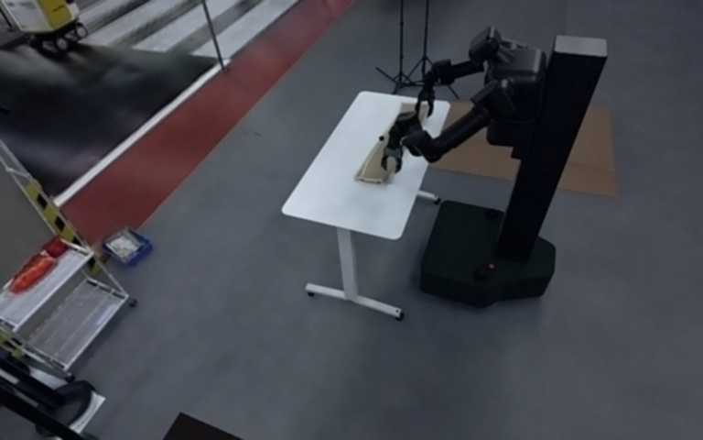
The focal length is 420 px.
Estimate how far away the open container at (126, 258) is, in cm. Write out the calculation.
Physical span ~ 18.2 cm
Edges: (114, 252), (132, 232)
Span in pixels = sqrt((132 - 114)**2 + (252 - 232)**2) = 27 px
Distance from the camera = focal length * physical span / span in pixels = 420 * 18.2 / 27 = 283.1 cm
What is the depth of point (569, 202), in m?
3.05
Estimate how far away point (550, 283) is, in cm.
258.6
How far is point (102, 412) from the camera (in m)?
2.23
